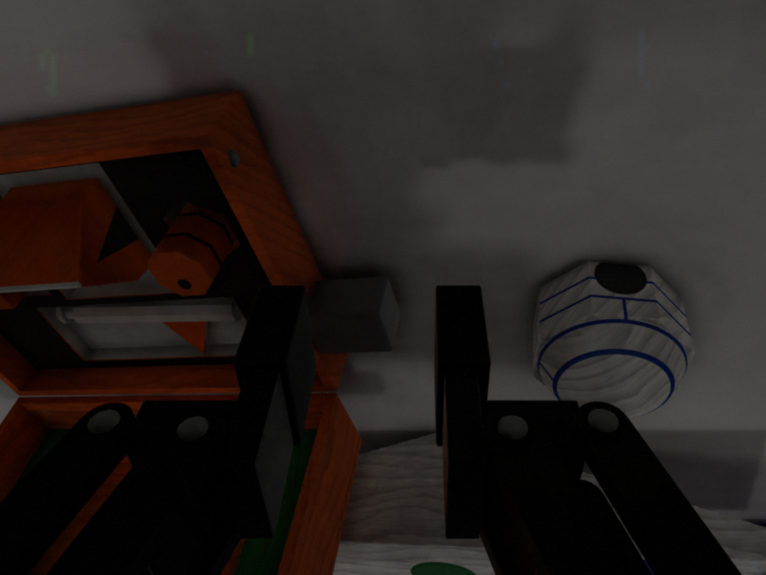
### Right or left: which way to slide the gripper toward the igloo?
From the hand's current position, the igloo is to the right.

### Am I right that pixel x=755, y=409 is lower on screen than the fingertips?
Yes.

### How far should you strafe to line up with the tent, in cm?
The horizontal offset in the image from the tool tip to the tent is 7.6 cm to the left.

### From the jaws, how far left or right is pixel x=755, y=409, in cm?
Measured sideways from the fingers, the position of pixel x=755, y=409 is 11.4 cm to the right.

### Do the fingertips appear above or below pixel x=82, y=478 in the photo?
In the photo, the fingertips are above pixel x=82, y=478.

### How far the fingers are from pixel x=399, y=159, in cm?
From the fingertips, the distance to pixel x=399, y=159 comes to 6.0 cm.

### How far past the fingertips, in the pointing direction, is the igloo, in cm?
The igloo lies ahead of the gripper tips, along the gripper axis, by 3.9 cm.

